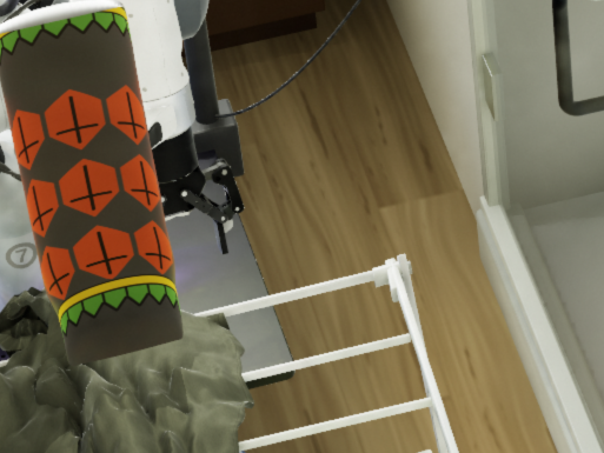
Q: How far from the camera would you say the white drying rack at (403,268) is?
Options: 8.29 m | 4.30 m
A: 4.30 m
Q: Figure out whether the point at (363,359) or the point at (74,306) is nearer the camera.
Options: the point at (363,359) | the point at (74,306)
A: the point at (74,306)
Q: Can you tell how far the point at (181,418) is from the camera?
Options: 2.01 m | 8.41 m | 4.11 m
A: 4.11 m
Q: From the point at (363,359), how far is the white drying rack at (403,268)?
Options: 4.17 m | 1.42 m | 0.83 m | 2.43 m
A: 1.42 m
